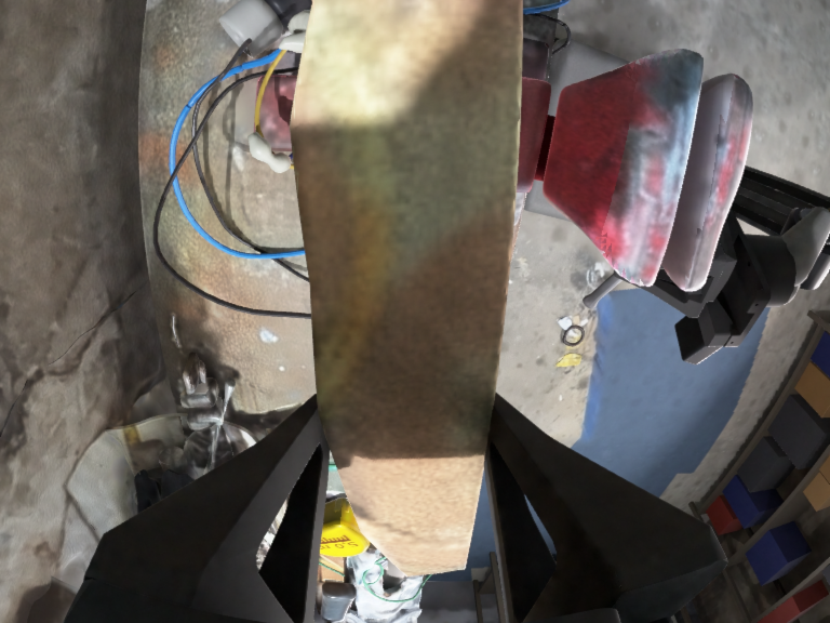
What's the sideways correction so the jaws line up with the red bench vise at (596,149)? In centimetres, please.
right by 7.9 centimetres

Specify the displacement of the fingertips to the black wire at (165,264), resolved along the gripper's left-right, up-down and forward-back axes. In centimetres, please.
left by 11.1 centimetres, up by 1.9 centimetres and forward by 7.2 centimetres

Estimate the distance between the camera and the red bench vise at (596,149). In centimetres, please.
around 15.0 centimetres

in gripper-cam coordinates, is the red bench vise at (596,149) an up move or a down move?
up

